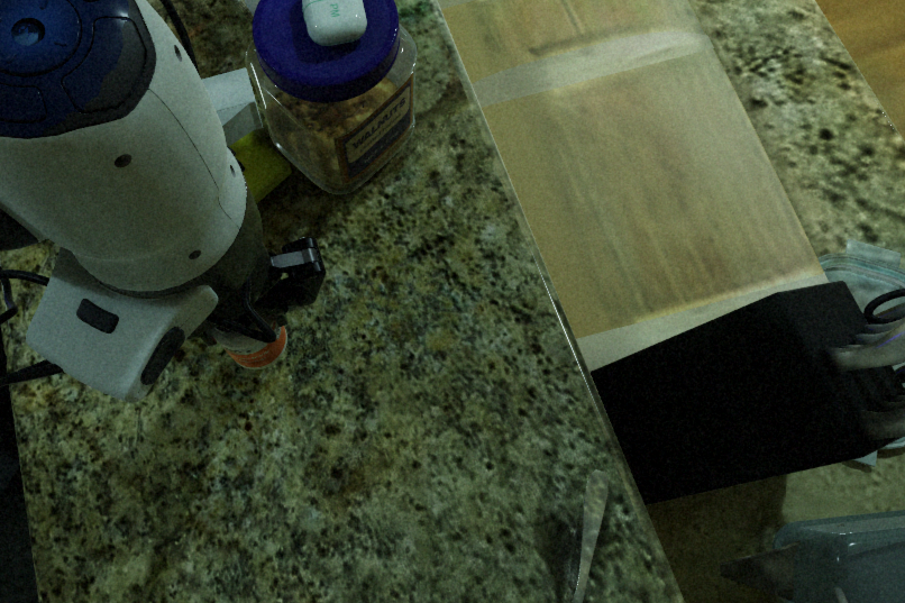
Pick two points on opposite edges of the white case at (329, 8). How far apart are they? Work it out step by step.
Real span ≈ 4.5 cm
Edge pixels: (303, 14), (362, 2)
Span in the image = √((362 - 303)² + (14 - 2)²) = 60 px
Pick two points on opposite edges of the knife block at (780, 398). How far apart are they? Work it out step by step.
Real span ≈ 13.0 cm
Edge pixels: (758, 299), (797, 472)
Span in the image = √((797 - 758)² + (472 - 299)²) = 177 px
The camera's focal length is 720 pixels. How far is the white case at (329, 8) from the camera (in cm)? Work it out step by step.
Depth = focal length × real span / span in the image = 720 × 4.5 / 60 = 54.0 cm
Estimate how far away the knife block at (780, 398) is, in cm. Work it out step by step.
Depth = focal length × real span / span in the image = 720 × 13.0 / 177 = 52.9 cm
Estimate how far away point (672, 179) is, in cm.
78.5
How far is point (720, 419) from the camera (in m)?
0.58
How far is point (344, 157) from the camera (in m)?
0.62
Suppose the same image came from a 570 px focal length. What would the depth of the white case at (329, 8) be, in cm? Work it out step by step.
Depth = focal length × real span / span in the image = 570 × 4.5 / 60 = 42.8 cm
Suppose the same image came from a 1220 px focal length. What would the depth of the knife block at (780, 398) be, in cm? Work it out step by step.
Depth = focal length × real span / span in the image = 1220 × 13.0 / 177 = 89.6 cm
